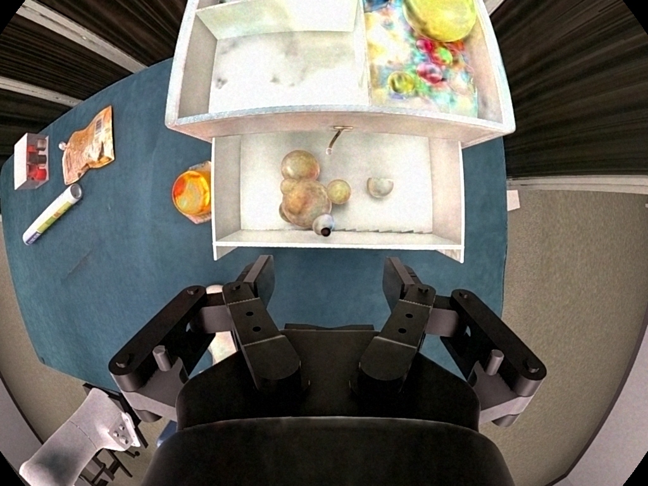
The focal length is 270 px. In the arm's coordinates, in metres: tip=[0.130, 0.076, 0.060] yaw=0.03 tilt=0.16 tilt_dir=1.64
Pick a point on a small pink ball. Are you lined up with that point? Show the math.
Small pink ball: pixel (432, 74)
Where the gripper would land: (329, 243)
Gap right in the image ≈ 0.063 m
Gap up in the image ≈ 0.124 m
Image right, in the arm's axes = (cos(yaw), sin(yaw)) = (cos(0.03), sin(0.03)) = (1.000, 0.030)
Image up, in the arm's axes = (-sin(yaw), cos(yaw)) = (-0.030, 1.000)
Move = gap right · image right + gap up · image up = 0.063 · (1.000, 0.030) + 0.124 · (-0.030, 1.000) = (0.059, 0.126) m
Target = tip + move = (0.130, 0.076) + (0.059, 0.126) = (0.189, 0.202) m
Distance to move = √(0.059² + 0.126²) = 0.139 m
Lined up (within 0.02 m)? 0.139 ≥ 0.02, so no
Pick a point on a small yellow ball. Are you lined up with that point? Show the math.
Small yellow ball: pixel (395, 80)
Where the gripper would land: (329, 243)
Gap right in the image ≈ 0.039 m
Gap up in the image ≈ 0.117 m
Image right, in the arm's axes = (cos(yaw), sin(yaw)) = (cos(0.03), sin(0.03)) = (1.000, 0.030)
Image up, in the arm's axes = (-sin(yaw), cos(yaw)) = (-0.030, 1.000)
Move = gap right · image right + gap up · image up = 0.039 · (1.000, 0.030) + 0.117 · (-0.030, 1.000) = (0.035, 0.118) m
Target = tip + move = (0.130, 0.076) + (0.035, 0.118) = (0.165, 0.194) m
Distance to move = √(0.035² + 0.118²) = 0.123 m
Lined up (within 0.02 m)? 0.123 ≥ 0.02, so no
